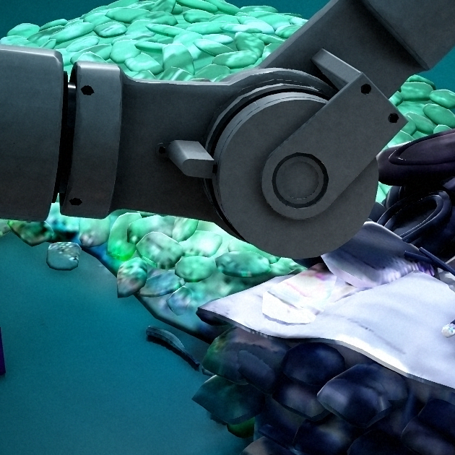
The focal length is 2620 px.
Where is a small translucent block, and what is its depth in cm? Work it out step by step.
Position in the image: (68, 260)
Endpoints: (46, 254), (79, 257)
Apparent span = √((79 - 46)² + (257 - 254)²) = 33 px
True span ≈ 2.9 cm
Depth = focal length × true span / apparent span = 2620 × 2.9 / 33 = 230.2 cm
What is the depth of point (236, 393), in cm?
200.9
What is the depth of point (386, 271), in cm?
196.1
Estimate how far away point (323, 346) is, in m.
1.955
